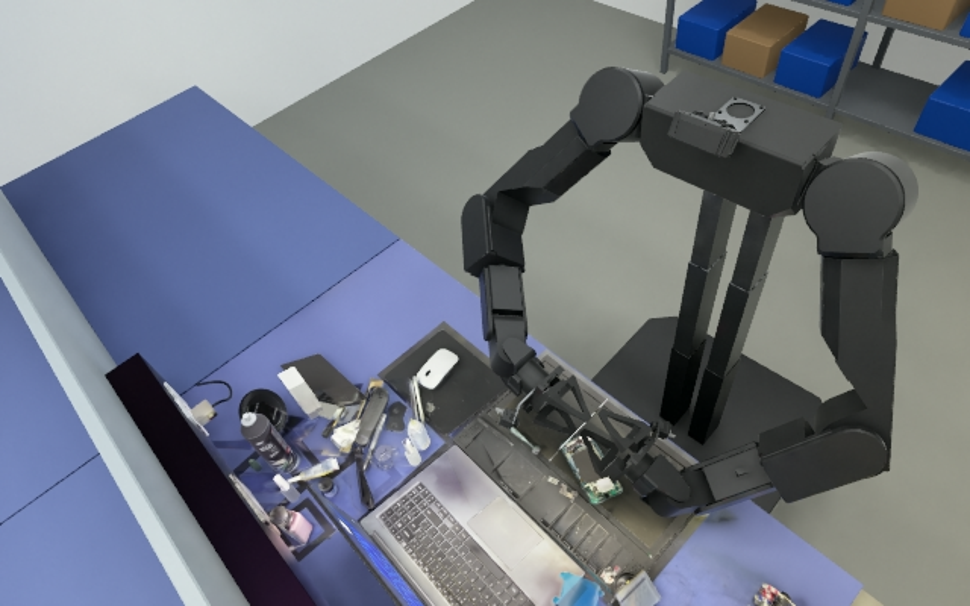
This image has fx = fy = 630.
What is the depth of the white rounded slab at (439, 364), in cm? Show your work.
Actual size: about 10.0 cm
Edges: (422, 384), (451, 352)
Size in pixels = sqrt((451 - 422)^2 + (384 - 352)^2) = 43 px
Distance = focal length * actual size / size in pixels = 630 * 10.0 / 43 = 146.5 cm
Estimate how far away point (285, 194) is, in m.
1.923
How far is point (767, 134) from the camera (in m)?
0.897
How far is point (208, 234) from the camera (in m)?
1.852
